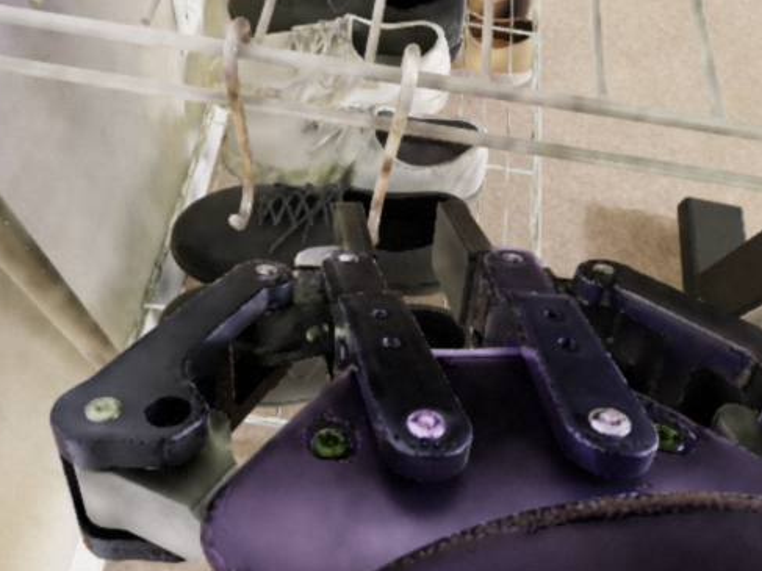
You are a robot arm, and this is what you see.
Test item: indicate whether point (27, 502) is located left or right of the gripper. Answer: left
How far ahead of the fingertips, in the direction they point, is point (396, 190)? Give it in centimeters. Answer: approx. 41.6 centimeters
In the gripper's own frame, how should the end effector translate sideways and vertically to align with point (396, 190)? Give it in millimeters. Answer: 75 millimeters to the right; 138 millimeters down
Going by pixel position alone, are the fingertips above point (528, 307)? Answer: yes
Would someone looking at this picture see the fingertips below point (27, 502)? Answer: no
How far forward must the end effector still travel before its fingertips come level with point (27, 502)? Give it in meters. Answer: approx. 0.156 meters
